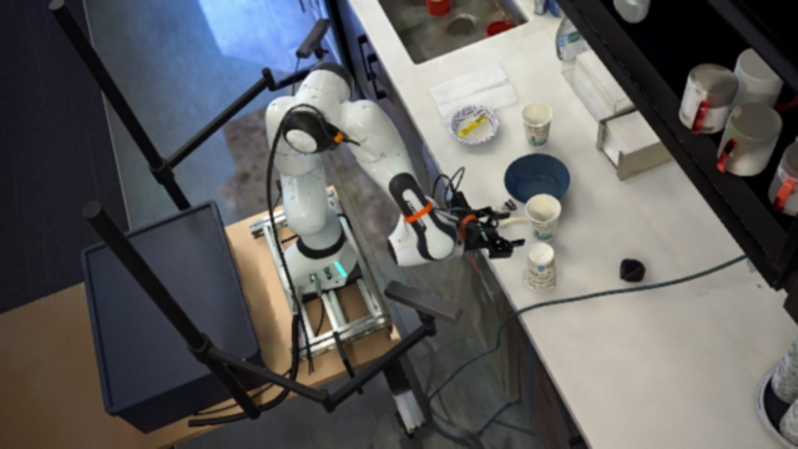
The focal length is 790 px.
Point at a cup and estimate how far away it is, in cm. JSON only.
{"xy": [550, 216], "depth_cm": 208.2}
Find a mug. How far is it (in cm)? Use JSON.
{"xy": [746, 157], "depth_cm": 129.9}
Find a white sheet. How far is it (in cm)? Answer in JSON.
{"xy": [484, 94], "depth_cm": 241.3}
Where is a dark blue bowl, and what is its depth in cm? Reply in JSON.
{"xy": [548, 170], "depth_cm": 218.2}
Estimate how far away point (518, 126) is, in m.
2.324
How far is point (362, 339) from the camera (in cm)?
213.9
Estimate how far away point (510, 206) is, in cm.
215.3
